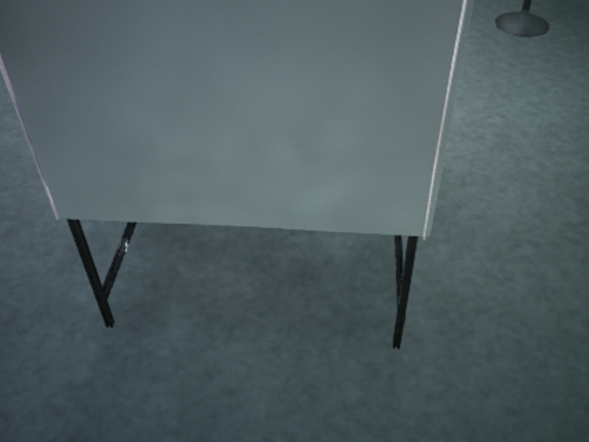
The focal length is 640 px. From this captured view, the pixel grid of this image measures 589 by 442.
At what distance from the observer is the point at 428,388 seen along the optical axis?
2.479m

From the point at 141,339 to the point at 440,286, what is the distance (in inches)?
51.68

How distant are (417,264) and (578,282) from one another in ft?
2.340

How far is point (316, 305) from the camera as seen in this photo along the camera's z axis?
2780mm

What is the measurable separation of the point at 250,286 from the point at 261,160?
1017mm

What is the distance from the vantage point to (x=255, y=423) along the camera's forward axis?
7.817 feet

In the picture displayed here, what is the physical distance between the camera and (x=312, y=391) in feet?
8.124

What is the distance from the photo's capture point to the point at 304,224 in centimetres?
216.0

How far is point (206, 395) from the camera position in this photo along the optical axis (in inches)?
97.20

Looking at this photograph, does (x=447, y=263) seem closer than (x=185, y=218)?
No

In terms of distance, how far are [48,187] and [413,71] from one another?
1.238m

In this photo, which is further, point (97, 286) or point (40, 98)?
point (97, 286)

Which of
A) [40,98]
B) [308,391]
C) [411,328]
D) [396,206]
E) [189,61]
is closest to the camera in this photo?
[189,61]

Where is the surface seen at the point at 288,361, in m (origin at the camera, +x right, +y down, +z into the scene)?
(-0.022, 0.562, 2.578)

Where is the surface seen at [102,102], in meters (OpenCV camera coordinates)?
(-0.561, -0.345, 1.882)

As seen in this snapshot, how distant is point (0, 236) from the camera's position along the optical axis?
3.112 m

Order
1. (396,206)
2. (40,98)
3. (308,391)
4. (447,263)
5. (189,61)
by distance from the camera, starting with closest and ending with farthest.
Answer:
(189,61) < (40,98) < (396,206) < (308,391) < (447,263)

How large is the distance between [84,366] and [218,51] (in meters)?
1.473

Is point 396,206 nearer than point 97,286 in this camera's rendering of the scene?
Yes

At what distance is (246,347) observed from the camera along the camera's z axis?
8.624 ft

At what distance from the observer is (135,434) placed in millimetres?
2357

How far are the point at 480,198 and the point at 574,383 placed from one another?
3.584 feet

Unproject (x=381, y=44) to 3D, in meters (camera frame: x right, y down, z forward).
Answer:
(0.228, -0.462, 1.685)
